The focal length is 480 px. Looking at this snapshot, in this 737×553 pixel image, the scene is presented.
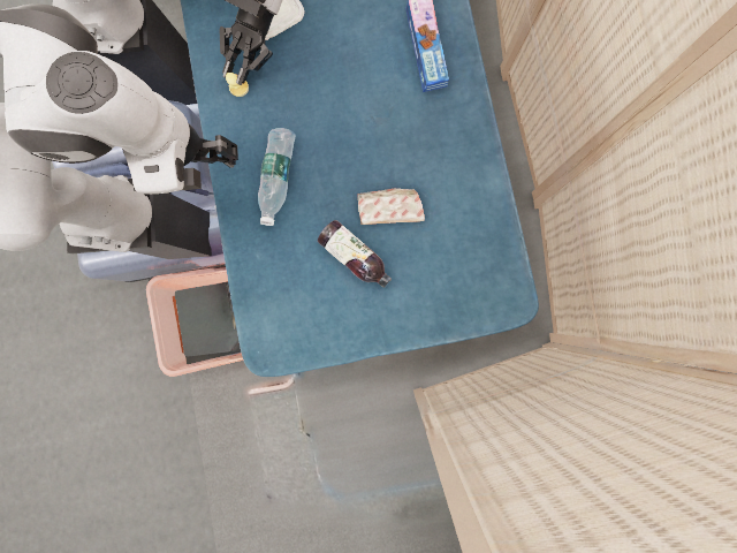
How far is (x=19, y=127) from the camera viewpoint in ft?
1.825

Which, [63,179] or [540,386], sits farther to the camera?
[540,386]

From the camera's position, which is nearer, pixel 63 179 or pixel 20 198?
pixel 20 198

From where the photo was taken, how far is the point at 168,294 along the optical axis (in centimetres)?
174.0

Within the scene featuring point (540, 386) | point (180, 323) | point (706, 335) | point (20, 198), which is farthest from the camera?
point (180, 323)

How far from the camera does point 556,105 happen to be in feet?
4.784

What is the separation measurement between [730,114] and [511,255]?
47.2cm

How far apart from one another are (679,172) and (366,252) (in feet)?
2.099

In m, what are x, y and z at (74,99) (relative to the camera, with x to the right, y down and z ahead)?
(-0.316, -0.190, 0.515)

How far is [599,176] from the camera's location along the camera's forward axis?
1.272m

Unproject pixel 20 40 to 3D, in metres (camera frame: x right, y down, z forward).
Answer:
(-0.403, -0.273, 0.556)

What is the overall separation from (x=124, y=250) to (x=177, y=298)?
55.9 centimetres

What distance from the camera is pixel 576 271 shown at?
150.4 cm

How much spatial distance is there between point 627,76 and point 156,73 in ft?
3.974

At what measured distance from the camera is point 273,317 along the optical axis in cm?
114.3

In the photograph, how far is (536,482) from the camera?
2.333 feet

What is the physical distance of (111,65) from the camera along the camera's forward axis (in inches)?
20.87
